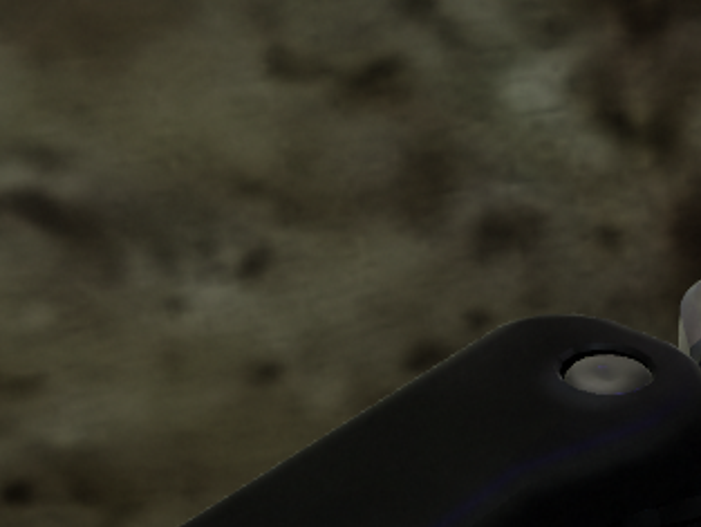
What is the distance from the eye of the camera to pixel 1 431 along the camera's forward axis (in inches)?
7.75

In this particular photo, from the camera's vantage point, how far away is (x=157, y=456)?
0.648ft

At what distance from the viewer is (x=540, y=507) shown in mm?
112

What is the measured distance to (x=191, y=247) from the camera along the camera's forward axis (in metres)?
0.19

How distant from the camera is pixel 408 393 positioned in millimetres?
118

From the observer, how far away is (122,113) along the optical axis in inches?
7.17

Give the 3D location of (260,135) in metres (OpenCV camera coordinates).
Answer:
(-0.007, -0.010, 0.183)

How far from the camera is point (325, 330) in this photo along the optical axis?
0.19m

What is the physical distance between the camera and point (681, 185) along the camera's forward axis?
7.22 inches

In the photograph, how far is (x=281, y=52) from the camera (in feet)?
0.59
